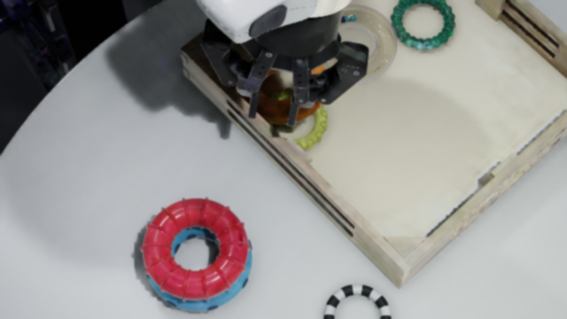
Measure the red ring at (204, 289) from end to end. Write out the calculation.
Actual size ≈ 9.7 cm
Edges: (145, 272), (244, 226)
Size in the image = √((244 - 145)² + (272 - 226)²) = 109 px
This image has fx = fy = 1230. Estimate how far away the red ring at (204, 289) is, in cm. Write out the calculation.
Depth = focal length · actual size / size in the image = 1230 · 9.7 / 109 = 109.5 cm
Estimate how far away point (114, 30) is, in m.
1.644
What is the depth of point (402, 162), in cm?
117.8
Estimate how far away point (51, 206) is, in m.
1.162
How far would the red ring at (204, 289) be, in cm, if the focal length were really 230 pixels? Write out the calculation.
Depth = focal length · actual size / size in the image = 230 · 9.7 / 109 = 20.5 cm
